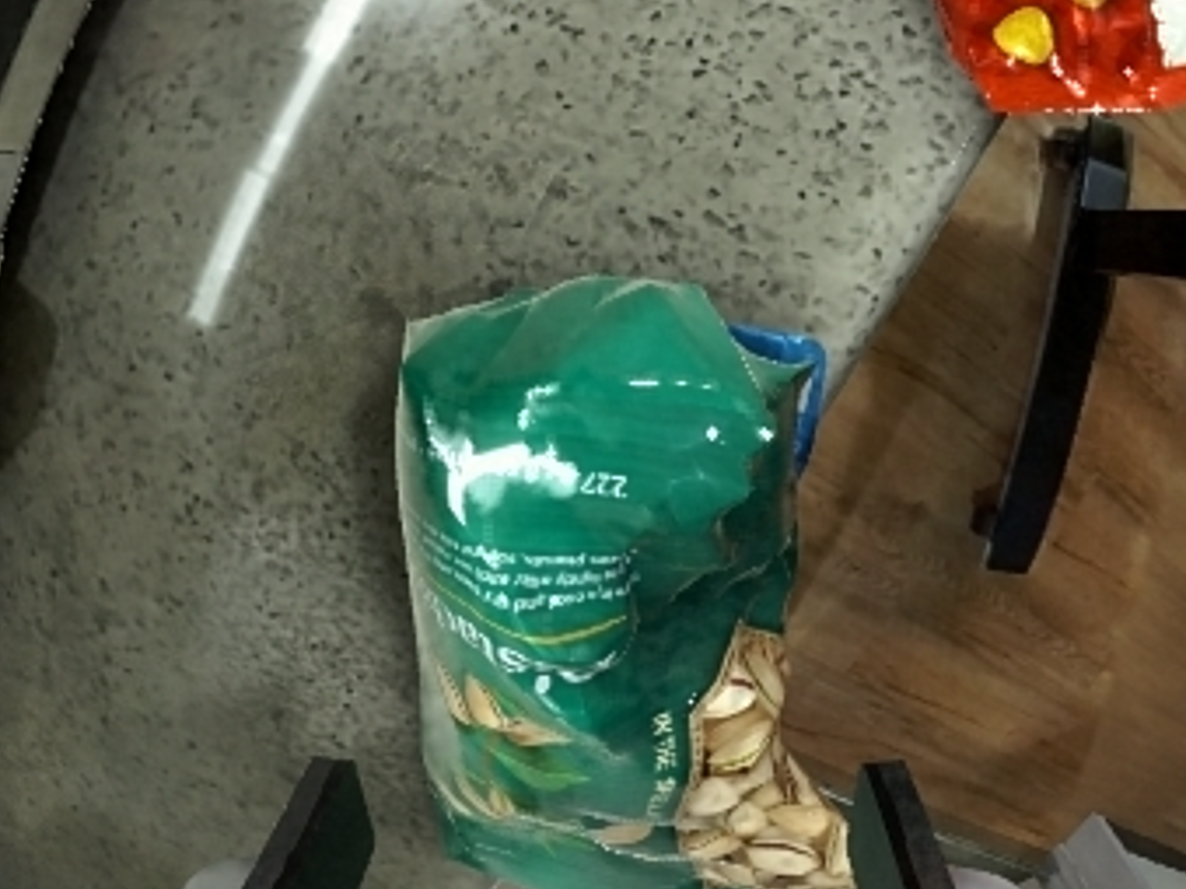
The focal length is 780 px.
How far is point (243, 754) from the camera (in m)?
0.234
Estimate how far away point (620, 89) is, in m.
0.176
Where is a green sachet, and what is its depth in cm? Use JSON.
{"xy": [558, 747], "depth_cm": 16.3}
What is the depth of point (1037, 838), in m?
1.340
